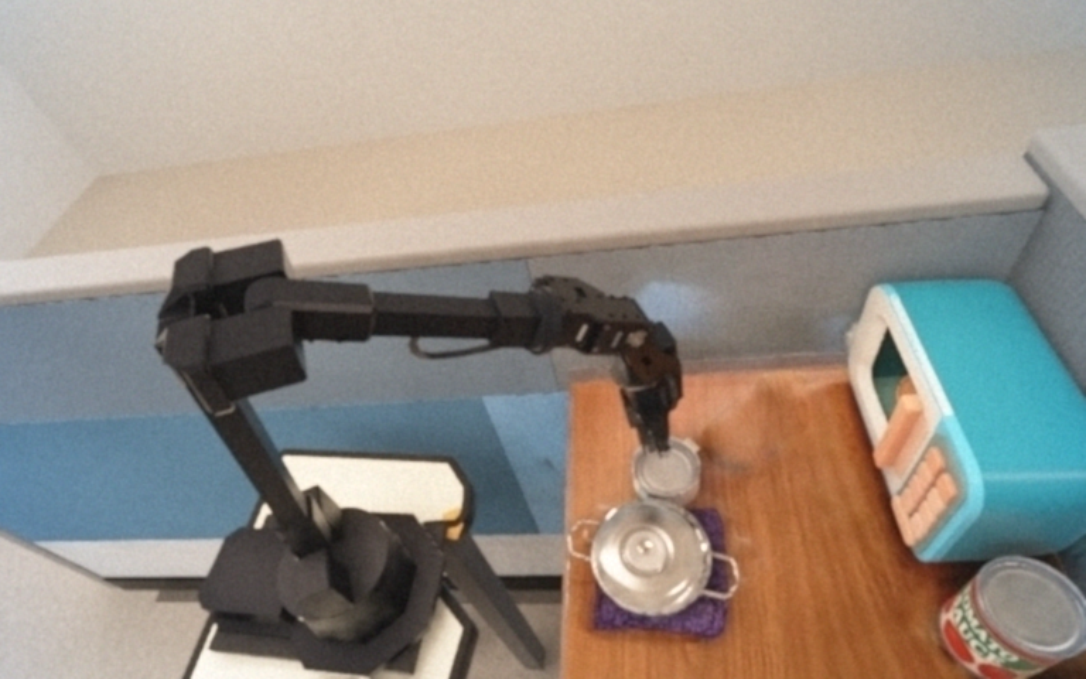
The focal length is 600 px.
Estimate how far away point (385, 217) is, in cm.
228.6
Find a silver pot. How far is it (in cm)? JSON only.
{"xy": [676, 509], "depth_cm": 55.0}
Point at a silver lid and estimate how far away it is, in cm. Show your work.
Position in the image: (639, 577)
Endpoints: (592, 558), (702, 558)
Apparent span = 702 - 592 = 110 px
True span ≈ 9.5 cm
Distance = focal length × true span / apparent span = 600 × 9.5 / 110 = 51.8 cm
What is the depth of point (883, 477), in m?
0.569
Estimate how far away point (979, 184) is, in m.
0.493
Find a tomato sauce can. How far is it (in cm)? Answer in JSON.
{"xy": [1008, 628], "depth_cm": 40.8}
